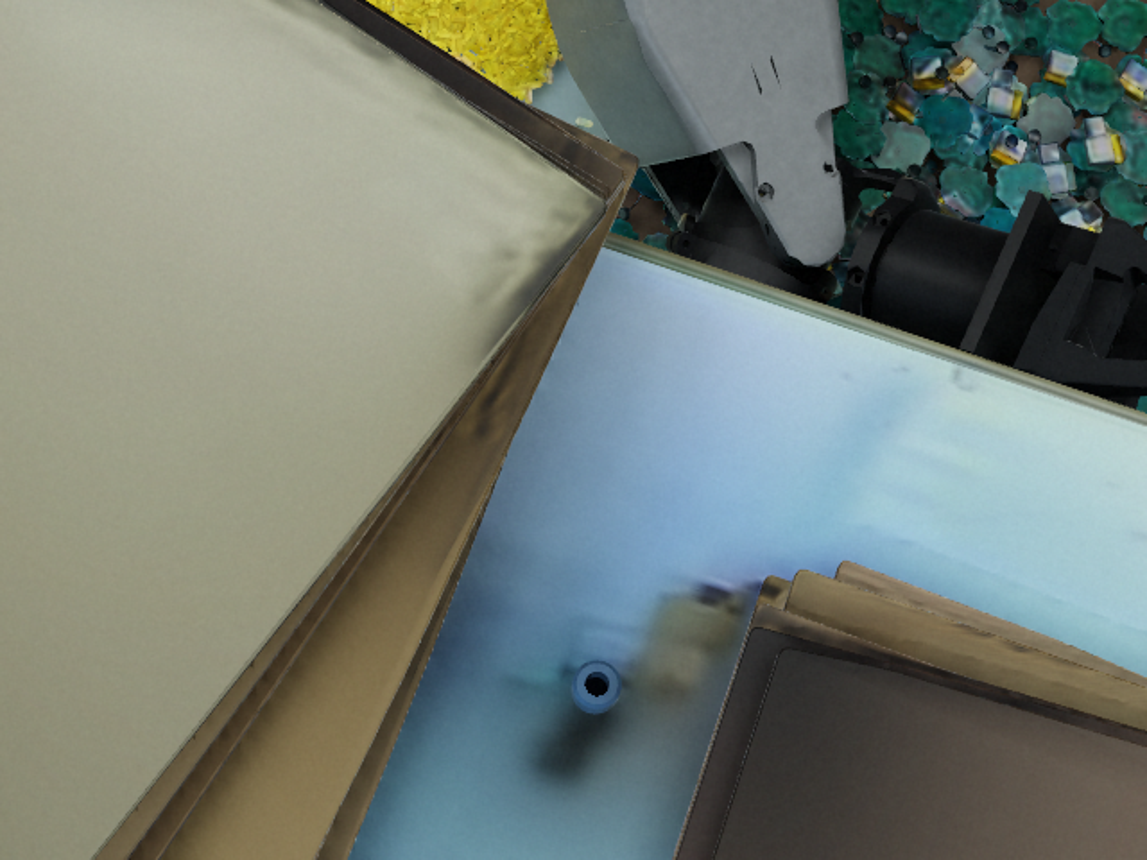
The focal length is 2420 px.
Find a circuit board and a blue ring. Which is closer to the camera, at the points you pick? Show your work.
Circuit board: at (934, 52), depth ≈ 108.0 cm
Blue ring: at (590, 696), depth ≈ 58.5 cm
Compare the depths: 58.5 < 108.0
Closer to the camera: blue ring
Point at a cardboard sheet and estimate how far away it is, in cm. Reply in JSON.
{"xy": [180, 773], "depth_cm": 53.2}
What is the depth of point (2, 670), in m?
0.535
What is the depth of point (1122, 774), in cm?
56.4
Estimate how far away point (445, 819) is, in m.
0.586
